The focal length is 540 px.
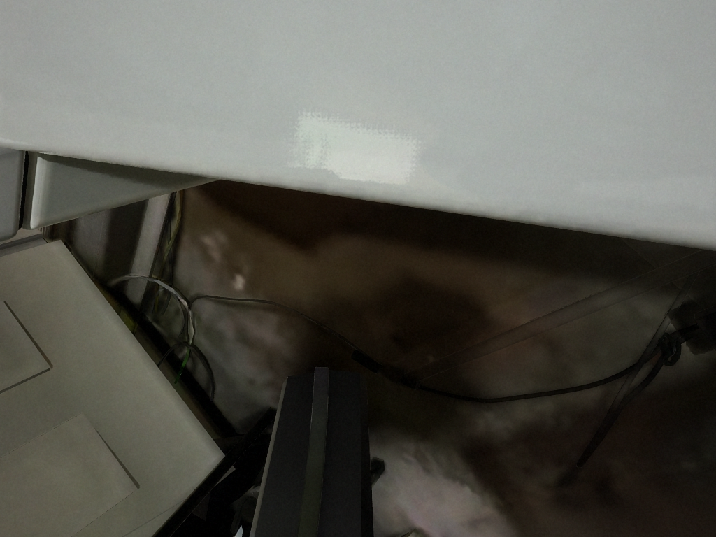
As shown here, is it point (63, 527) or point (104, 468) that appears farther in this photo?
point (104, 468)

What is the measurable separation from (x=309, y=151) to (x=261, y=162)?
0.45 inches

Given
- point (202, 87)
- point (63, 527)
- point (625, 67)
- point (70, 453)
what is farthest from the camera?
point (70, 453)

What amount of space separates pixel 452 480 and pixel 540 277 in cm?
55.2

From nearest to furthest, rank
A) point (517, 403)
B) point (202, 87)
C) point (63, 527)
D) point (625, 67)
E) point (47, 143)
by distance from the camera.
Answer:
1. point (625, 67)
2. point (202, 87)
3. point (47, 143)
4. point (517, 403)
5. point (63, 527)

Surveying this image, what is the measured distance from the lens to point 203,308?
1.551m

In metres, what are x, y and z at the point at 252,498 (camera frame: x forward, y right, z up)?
(1.414, -0.278, -0.605)

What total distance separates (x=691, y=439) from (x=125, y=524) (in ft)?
3.744

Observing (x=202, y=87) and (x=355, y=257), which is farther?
(x=355, y=257)

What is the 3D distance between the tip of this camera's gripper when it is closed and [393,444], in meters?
1.275

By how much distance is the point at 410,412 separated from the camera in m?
1.226

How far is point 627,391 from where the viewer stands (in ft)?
3.031

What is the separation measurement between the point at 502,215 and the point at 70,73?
7.3 centimetres

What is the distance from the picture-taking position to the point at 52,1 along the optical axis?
0.075m

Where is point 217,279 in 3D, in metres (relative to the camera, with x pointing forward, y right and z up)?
(1.470, -0.385, -0.030)

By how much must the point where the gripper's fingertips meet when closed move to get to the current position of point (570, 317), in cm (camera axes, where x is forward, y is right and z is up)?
(82.5, 36.5, -5.8)

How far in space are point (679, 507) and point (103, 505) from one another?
1.157m

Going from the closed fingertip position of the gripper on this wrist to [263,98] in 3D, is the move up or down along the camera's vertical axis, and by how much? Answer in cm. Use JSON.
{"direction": "up", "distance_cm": 4.6}

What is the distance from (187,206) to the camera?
4.725ft

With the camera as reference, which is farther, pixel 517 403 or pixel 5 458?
pixel 5 458

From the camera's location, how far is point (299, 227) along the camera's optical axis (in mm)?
1233

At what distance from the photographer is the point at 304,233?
1.230 metres

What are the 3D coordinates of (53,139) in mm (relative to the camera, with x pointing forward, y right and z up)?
(113, -64, 27)

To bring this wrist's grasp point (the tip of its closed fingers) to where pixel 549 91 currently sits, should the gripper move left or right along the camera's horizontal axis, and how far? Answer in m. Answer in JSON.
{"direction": "right", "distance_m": 0.023}

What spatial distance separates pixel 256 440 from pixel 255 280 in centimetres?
47.7

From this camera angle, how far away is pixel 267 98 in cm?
7.0

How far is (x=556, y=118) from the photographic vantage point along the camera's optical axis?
5.2cm
